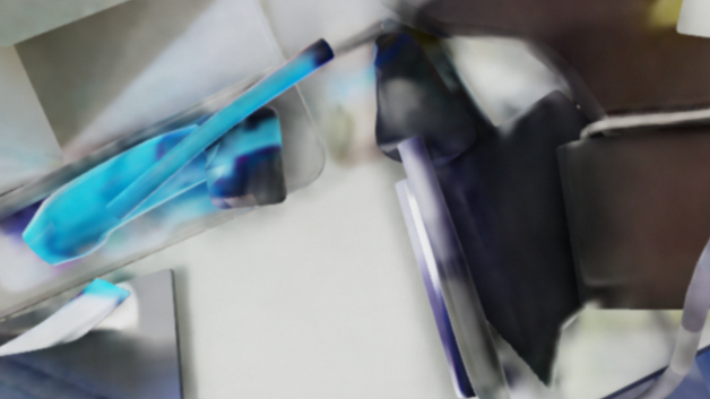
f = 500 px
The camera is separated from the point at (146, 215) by 18.4 cm.
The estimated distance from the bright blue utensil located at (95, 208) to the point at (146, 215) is 2.2 cm.
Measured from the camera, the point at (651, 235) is 16.3 cm away.
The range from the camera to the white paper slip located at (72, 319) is 17.8 cm.
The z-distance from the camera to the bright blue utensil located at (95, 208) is 16.3 cm.
